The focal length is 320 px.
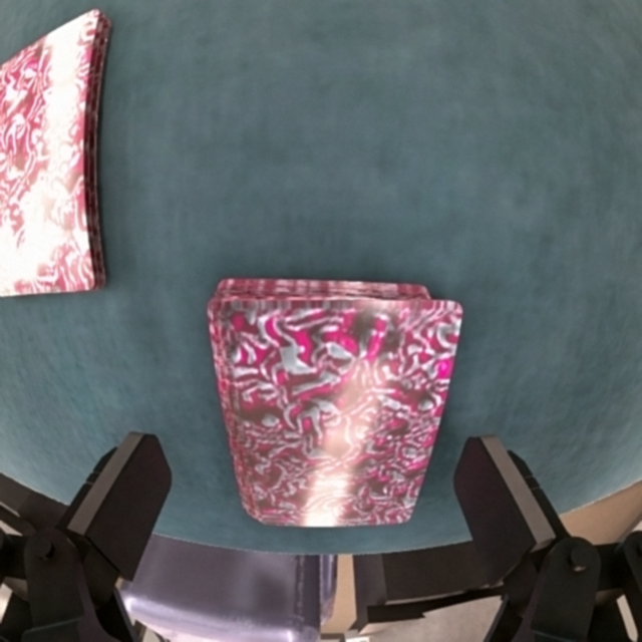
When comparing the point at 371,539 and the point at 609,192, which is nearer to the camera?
the point at 609,192

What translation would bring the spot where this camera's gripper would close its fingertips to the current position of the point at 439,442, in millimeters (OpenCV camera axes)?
(46, 8, 20)

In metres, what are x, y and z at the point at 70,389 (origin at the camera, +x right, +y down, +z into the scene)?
(-0.102, 0.028, 0.098)

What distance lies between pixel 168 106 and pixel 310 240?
5.5cm

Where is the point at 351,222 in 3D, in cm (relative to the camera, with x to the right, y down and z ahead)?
(0.8, -2.5, 7.7)

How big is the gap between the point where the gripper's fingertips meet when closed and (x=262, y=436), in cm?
1.5

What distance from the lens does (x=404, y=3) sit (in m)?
0.052

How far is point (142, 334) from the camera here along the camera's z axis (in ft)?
0.291

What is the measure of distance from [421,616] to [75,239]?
12.51 inches

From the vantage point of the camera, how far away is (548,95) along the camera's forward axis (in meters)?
0.060

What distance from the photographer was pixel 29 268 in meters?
0.071

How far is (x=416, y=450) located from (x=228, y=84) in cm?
11.6

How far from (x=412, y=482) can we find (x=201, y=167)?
0.114 metres

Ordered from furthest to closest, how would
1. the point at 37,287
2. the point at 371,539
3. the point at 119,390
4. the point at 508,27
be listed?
the point at 371,539
the point at 119,390
the point at 37,287
the point at 508,27

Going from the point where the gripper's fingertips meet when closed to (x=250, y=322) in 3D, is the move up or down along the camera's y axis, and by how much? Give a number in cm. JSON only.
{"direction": "up", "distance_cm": 3.7}

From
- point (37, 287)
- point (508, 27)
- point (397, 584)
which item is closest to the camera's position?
point (508, 27)

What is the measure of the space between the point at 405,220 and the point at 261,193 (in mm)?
37

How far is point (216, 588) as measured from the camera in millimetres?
210

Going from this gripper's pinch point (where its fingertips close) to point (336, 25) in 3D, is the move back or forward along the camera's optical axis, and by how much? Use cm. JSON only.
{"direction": "back", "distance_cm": 2.7}

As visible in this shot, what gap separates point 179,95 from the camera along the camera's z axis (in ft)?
0.207

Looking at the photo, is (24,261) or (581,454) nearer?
(24,261)

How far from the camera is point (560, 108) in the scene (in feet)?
0.199

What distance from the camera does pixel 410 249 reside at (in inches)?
3.11

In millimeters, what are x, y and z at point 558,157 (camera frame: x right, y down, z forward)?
(71, -49, 67)

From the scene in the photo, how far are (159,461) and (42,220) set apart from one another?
0.266 ft

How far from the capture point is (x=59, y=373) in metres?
0.096

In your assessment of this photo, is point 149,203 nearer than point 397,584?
Yes
